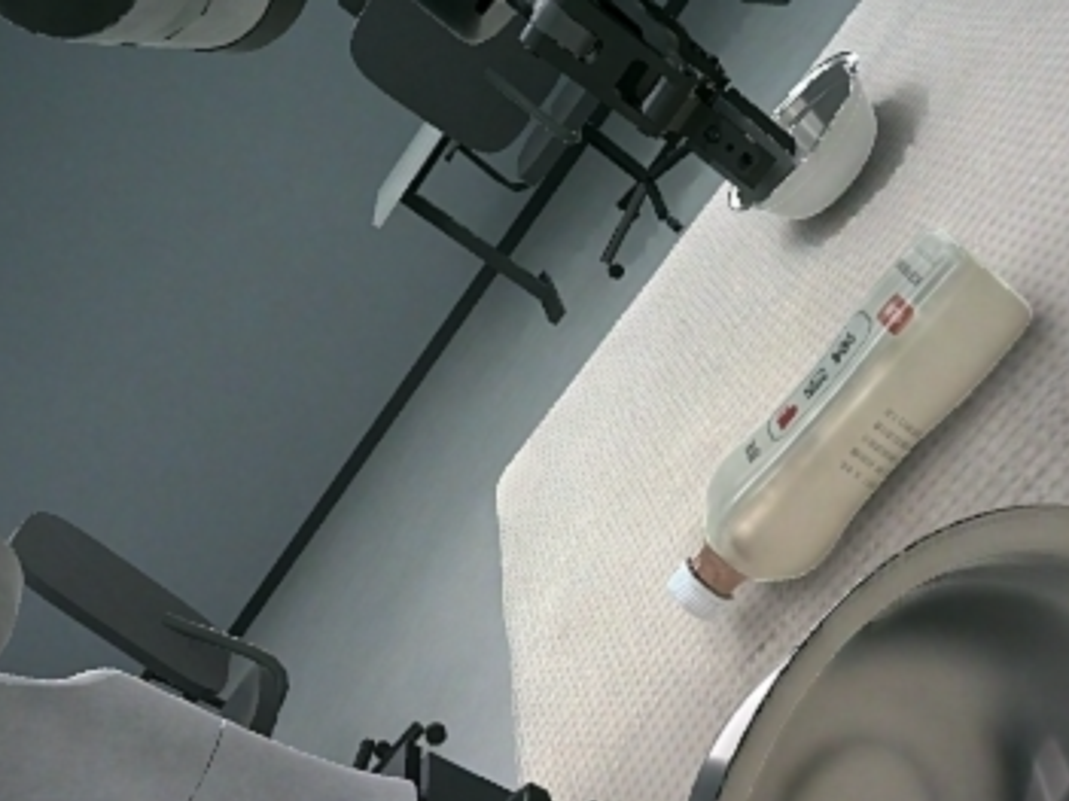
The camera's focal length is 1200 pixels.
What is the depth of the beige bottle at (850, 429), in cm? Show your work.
Actual span: about 6.1 cm
Opposite edges: (798, 384), (894, 468)
Span in the image = sqrt((894 - 798)^2 + (468 - 384)^2) = 128 px
Depth = focal length * actual span / span in the image = 1200 * 6.1 / 128 = 57.2 cm
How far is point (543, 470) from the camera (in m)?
1.04
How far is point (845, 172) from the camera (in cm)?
79.3
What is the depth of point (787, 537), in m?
0.57
